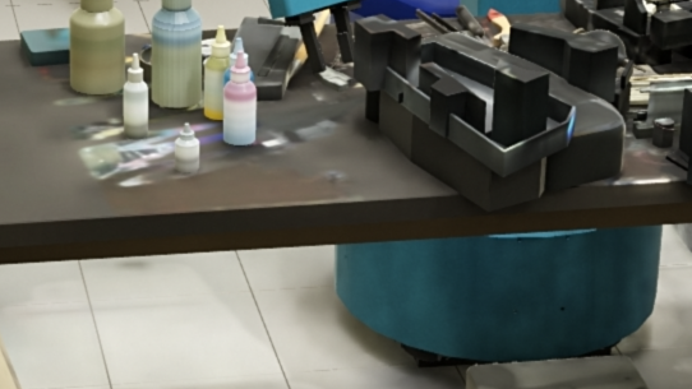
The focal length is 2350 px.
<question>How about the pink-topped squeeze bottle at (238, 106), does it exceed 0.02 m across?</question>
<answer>Yes.</answer>
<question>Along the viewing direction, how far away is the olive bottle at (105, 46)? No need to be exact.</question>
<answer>Relative to the camera, the olive bottle at (105, 46) sits at a depth of 3.1 m.</answer>
